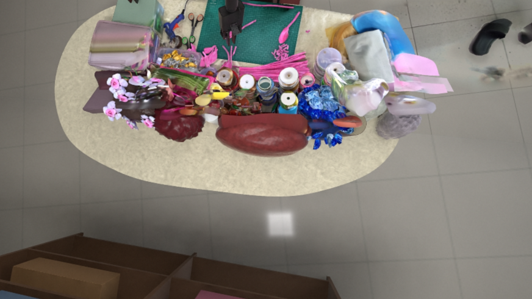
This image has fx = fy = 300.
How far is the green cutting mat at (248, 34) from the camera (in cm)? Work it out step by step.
True size ≈ 29.9 cm
Endpoints: (245, 62), (253, 0)
Size in pixels = √((253 − 245)² + (62 − 0)²) = 63 px
Depth = focal length × true size ÷ size in pixels = 300 × 29.9 ÷ 63 = 142.4 cm
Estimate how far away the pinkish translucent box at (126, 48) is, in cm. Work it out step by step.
True size ≈ 29.0 cm
Endpoints: (91, 43), (154, 52)
Size in pixels = √((154 − 91)² + (52 − 43)²) = 64 px
Depth = focal length × true size ÷ size in pixels = 300 × 29.0 ÷ 64 = 135.9 cm
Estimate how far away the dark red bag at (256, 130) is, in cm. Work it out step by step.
True size ≈ 33.4 cm
Endpoints: (218, 124), (307, 140)
Size in pixels = √((307 − 218)² + (140 − 124)²) = 90 px
Depth = focal length × true size ÷ size in pixels = 300 × 33.4 ÷ 90 = 111.3 cm
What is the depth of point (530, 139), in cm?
177.3
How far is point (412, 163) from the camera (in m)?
1.866
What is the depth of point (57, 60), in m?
2.412
